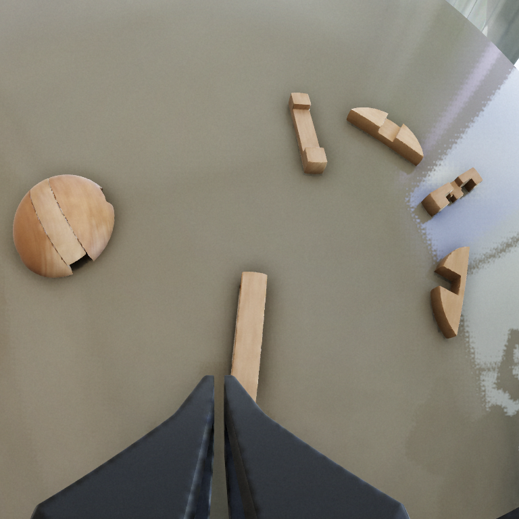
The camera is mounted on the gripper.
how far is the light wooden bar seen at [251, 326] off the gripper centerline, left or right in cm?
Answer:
1.4 to the right
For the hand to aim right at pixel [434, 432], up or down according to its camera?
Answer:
down
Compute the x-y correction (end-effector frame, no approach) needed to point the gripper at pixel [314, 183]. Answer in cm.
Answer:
5.3 to the right, then 5.7 up
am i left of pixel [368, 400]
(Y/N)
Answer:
Y
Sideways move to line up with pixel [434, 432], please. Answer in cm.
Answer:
10.8 to the right
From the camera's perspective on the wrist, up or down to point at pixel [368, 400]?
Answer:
down
